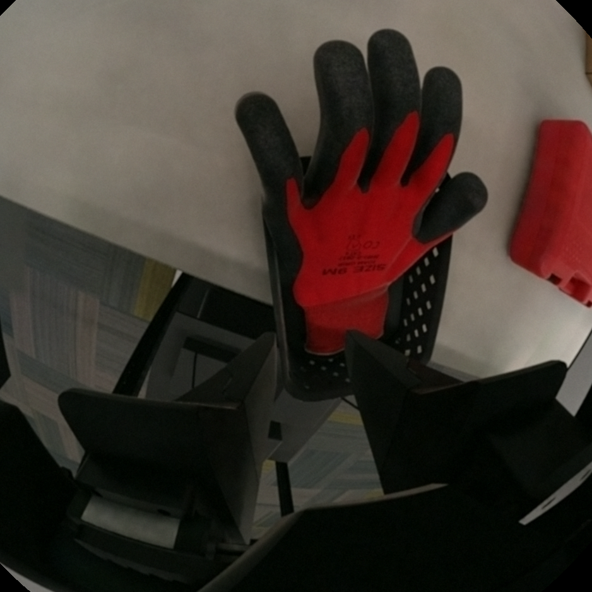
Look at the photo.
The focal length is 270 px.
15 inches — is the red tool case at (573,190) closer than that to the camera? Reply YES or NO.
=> YES
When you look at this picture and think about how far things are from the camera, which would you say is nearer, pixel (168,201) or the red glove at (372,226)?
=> the red glove at (372,226)
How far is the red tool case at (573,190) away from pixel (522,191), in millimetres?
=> 70 millimetres
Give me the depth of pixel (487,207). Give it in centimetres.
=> 23.6 centimetres
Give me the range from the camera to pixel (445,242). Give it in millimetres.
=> 184 millimetres
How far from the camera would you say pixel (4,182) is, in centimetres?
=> 14.5 centimetres
